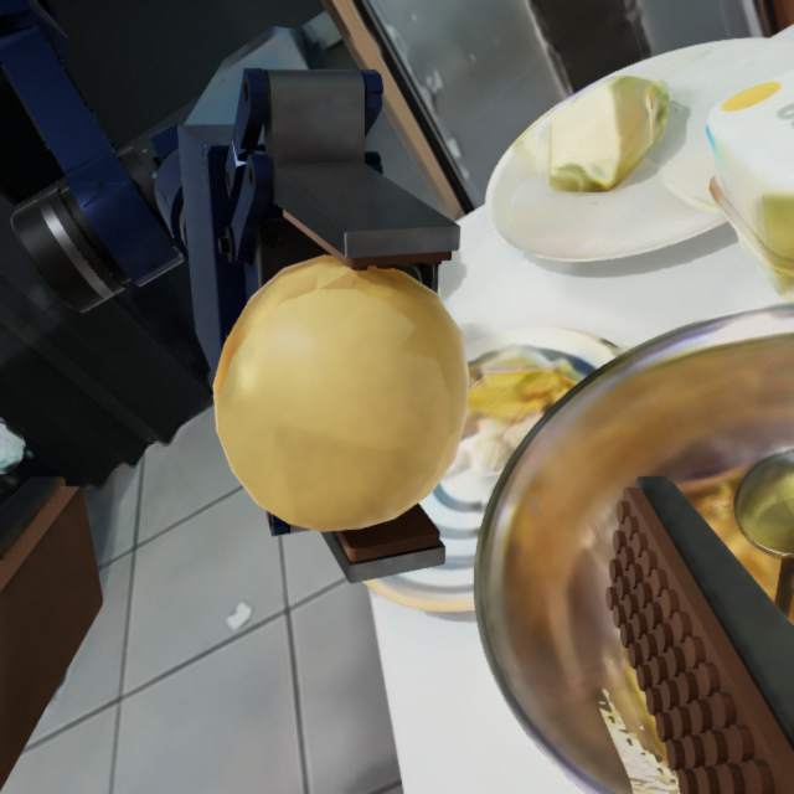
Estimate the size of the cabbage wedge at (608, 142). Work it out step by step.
Real size ≈ 8.1 cm
Edge pixels: (608, 78), (608, 192)
Size in pixels = 192 - 78 = 114 px
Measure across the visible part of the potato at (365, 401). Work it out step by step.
Real size ≈ 4.8 cm
Edge pixels: (218, 366), (463, 425)
Size in pixels = sqrt((463 - 218)^2 + (425 - 366)^2) = 252 px
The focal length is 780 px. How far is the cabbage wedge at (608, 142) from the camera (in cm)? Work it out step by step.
Distance = focal length * real size / size in pixels = 780 * 8.1 / 114 = 55.4 cm
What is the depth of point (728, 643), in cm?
7.9
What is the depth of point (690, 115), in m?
0.612
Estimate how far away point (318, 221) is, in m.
0.149
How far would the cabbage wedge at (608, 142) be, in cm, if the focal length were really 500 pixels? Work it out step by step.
Distance = focal length * real size / size in pixels = 500 * 8.1 / 114 = 35.5 cm
